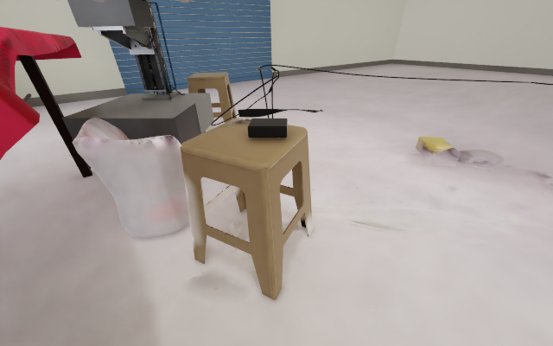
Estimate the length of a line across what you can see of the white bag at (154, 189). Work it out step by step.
Actual size ≈ 49.8 cm
Opposite edges: (115, 126), (180, 230)
Size in pixels = √((180 - 115)² + (230 - 126)²) = 123 px
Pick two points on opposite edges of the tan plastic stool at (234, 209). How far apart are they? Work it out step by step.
Actual size ≈ 43.1 cm
Opposite edges: (188, 212), (310, 206)
Size in pixels = √((310 - 188)² + (212 - 206)²) = 122 px
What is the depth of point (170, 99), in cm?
137.7
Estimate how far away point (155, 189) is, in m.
0.840
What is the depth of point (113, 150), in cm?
70.6
